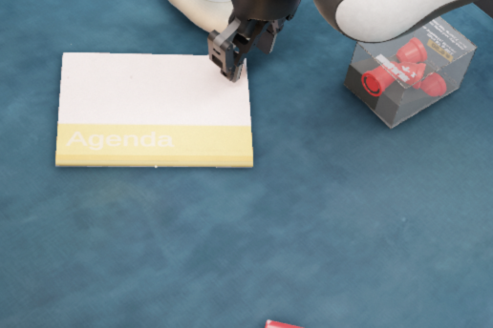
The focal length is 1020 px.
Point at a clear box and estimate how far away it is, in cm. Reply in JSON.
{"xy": [402, 78], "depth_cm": 109.0}
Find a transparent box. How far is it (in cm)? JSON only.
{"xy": [364, 88], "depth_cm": 114.1}
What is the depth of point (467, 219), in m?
1.085
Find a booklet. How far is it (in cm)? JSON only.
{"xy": [122, 119], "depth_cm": 108.9}
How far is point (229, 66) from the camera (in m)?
1.062
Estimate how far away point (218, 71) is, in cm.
114.6
